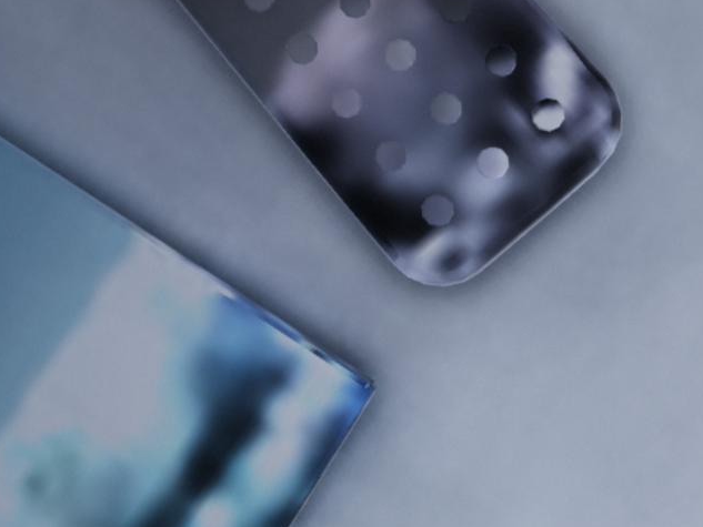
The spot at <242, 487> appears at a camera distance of 0.168 meters.
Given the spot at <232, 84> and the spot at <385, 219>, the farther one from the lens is the spot at <232, 84>.
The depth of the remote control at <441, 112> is 0.149 meters.
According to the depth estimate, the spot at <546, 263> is 0.164 meters from the camera.
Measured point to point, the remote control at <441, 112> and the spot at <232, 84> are 0.055 meters apart.
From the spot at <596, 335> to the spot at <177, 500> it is 0.096 meters.
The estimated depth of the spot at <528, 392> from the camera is 0.165 meters.
